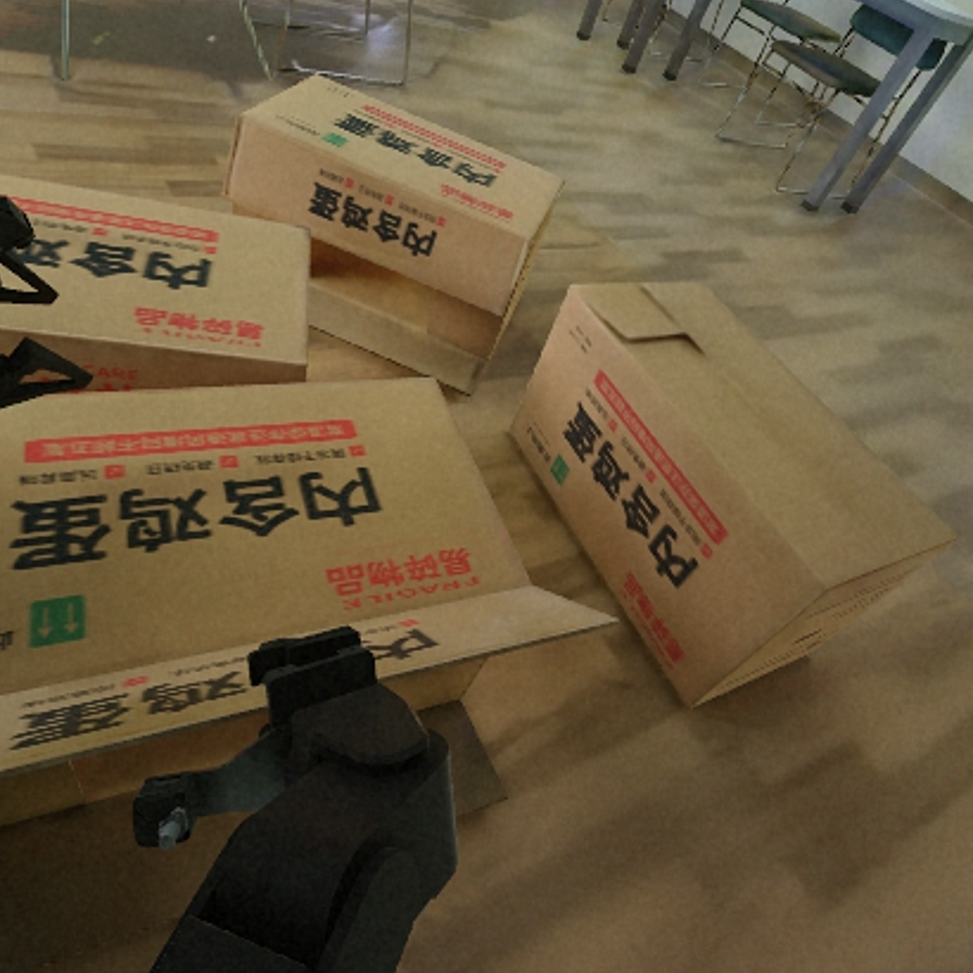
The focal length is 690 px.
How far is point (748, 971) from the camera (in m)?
0.84
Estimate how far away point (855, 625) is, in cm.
128.7
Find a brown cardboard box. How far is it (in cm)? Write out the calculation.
Location: (399, 198)
Endpoints: (228, 165), (521, 289)
Size in the image = √((521 − 228)² + (289 − 165)²) = 318 px
True size ≈ 62.1 cm
Distance = focal length × true size / size in the image = 690 × 62.1 / 318 = 134.7 cm
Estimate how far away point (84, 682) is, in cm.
55.0
